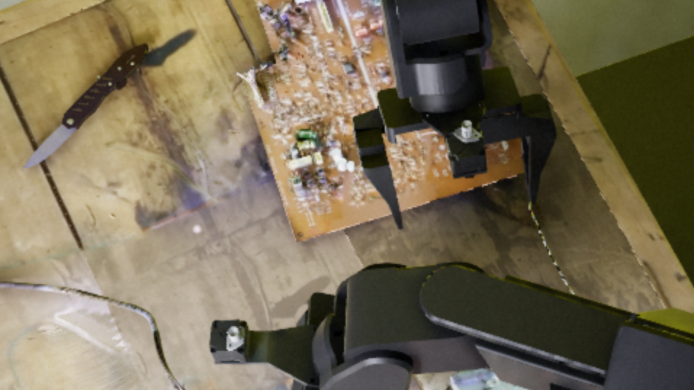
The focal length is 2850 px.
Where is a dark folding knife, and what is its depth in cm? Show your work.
Pixel: (90, 99)
Endpoints: (33, 153), (148, 46)
Size in pixels = √((148 − 33)² + (153 − 46)²) = 157 px
Physical size ≈ 13.1 cm
Depth = focal length × physical size ÷ size in pixels = 2850 × 13.1 ÷ 157 = 237.8 cm
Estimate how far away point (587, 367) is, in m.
1.88
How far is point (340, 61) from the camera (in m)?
2.33
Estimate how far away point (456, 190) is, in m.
2.26
